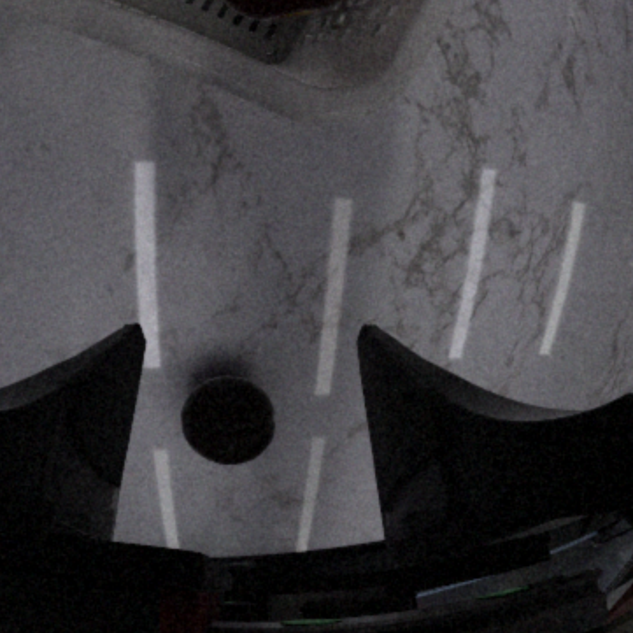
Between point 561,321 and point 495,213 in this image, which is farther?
point 561,321

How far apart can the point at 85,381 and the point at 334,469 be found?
10.97 inches

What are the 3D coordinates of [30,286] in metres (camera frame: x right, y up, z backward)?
(-0.173, 0.017, -0.231)

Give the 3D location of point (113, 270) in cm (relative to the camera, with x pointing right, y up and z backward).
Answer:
(-11.9, 2.6, -24.2)

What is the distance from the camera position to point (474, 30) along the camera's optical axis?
234 millimetres

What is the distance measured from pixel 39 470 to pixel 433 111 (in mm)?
270

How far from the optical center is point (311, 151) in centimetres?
24.3

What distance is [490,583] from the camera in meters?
0.517

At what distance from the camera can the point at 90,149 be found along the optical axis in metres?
0.211

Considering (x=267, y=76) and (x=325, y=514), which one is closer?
(x=267, y=76)

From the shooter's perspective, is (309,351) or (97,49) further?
(309,351)

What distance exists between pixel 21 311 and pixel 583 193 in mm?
413

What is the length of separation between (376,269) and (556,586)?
0.255 metres

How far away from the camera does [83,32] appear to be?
0.108 m

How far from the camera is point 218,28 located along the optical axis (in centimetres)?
19.8

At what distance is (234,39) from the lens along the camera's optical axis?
20.2 cm

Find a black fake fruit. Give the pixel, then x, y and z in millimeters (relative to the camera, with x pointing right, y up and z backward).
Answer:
(228, 426), at (-49, -63, -243)

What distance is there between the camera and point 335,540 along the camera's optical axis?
0.385 m
